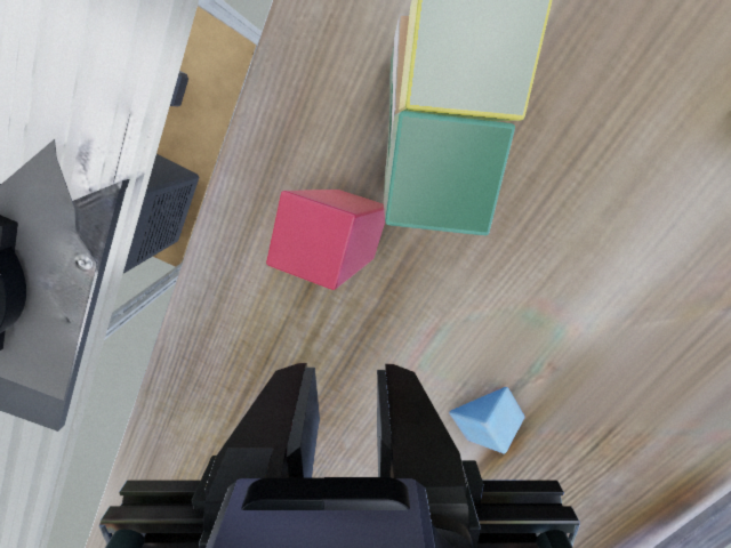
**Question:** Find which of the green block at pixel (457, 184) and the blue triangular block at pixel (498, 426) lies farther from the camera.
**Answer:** The blue triangular block lies farther out.

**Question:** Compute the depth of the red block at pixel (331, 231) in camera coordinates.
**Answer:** Depth: 12.6 centimetres.

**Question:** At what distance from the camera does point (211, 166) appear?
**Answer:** Around 71.6 centimetres.

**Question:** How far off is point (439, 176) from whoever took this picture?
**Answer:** About 9.4 centimetres from the camera.

